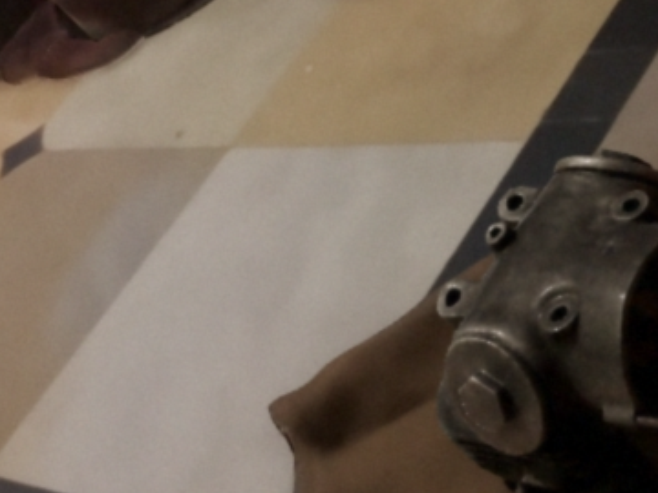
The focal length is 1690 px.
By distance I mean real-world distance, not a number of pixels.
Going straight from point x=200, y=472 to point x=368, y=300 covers 145mm.
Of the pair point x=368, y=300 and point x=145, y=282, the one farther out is point x=145, y=282.
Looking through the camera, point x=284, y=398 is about 968mm away.
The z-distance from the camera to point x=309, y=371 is 1009mm.
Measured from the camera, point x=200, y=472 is 1002mm away.
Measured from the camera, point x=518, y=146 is 1049mm away.
